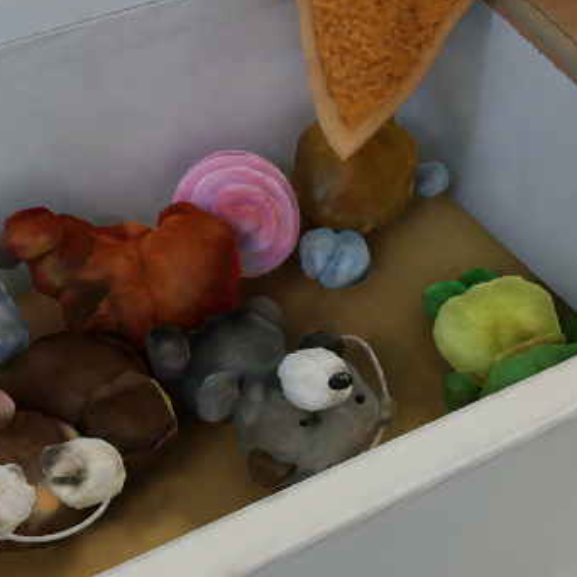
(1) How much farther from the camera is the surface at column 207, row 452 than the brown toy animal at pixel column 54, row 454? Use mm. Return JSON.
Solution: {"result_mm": 46}
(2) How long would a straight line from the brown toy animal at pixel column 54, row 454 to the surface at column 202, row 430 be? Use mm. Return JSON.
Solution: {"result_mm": 62}
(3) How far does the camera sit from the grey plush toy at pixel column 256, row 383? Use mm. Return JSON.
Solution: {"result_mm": 279}
